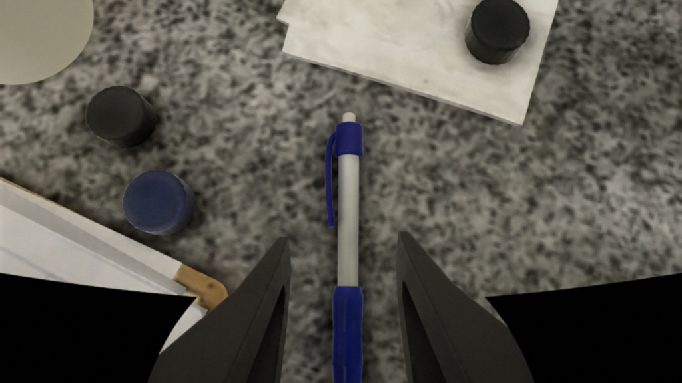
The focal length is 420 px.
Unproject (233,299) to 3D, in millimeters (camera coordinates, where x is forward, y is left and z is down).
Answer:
(94, 24, 24)

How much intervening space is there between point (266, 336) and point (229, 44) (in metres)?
0.141

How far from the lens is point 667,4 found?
0.204 meters

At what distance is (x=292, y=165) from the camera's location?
7.34 inches

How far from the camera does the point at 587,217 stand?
182 mm

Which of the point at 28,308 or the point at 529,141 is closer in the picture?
the point at 28,308

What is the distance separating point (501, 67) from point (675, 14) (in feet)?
0.301

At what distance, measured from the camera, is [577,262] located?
0.178 m

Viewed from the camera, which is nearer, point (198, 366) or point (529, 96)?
point (198, 366)

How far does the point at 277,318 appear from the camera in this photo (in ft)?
0.395

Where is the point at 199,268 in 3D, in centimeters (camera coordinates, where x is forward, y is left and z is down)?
(17.7, 5.9, 3.3)

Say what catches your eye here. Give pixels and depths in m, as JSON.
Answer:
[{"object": "black vial cap", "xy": [500, 32], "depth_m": 0.182}, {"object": "blue cap", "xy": [159, 213], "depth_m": 0.168}]

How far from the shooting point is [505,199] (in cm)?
18.3

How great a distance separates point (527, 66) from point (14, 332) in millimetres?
213

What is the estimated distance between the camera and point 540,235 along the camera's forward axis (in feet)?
0.591

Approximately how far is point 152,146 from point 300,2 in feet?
0.318

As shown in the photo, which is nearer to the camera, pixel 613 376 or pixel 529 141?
pixel 613 376

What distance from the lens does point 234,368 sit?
0.243ft
